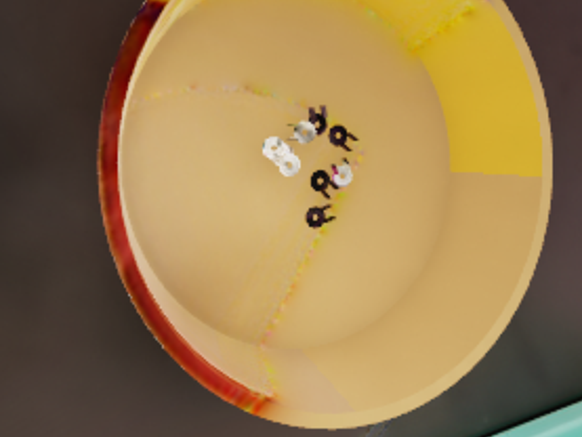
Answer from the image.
1. How far off is the round yellow tub at column 183, row 259 from whoever took this picture?
approximately 30.3cm
2. What depth would a depth sensor at the camera report for pixel column 246, row 314?
approximately 31.8cm
3. What is the depth value of pixel column 291, row 183?
approximately 32.1cm
4. Distance, the round yellow tub at column 183, row 259 to pixel column 291, row 183?
approximately 5.9cm
5. Depth estimate for pixel column 391, row 238, please.
approximately 34.8cm
6. Let me know the depth of pixel column 280, row 38.
approximately 31.1cm
